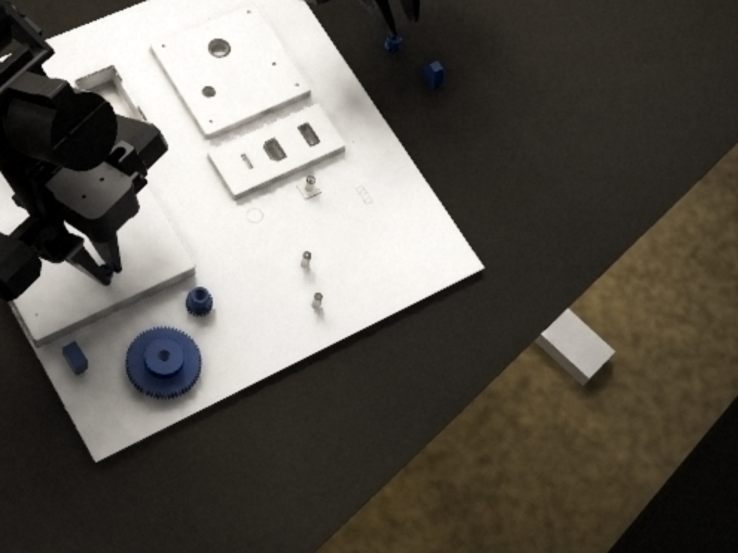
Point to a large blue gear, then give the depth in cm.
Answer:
(152, 342), 119.8 cm

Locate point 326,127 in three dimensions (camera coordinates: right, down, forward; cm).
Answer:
(-3.9, -13.7, 132.9)

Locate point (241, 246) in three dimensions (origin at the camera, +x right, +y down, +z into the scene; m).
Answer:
(-0.111, -0.027, 1.272)

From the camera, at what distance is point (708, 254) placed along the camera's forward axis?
7.423 ft

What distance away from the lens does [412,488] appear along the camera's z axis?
6.629 ft

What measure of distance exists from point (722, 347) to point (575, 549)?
40.6cm

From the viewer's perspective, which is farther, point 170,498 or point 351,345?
point 351,345

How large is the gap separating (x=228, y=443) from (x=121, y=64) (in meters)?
0.376

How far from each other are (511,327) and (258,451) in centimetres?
25.4

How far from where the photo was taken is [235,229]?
1278 mm

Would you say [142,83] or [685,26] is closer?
[142,83]

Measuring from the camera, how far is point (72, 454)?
3.848ft

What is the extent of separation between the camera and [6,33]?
41.07 inches

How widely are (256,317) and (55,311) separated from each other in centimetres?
16.9

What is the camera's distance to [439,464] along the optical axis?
80.40 inches

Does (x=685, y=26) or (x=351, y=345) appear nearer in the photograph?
(x=351, y=345)

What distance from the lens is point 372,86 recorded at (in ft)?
4.505

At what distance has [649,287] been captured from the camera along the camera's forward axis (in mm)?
2220
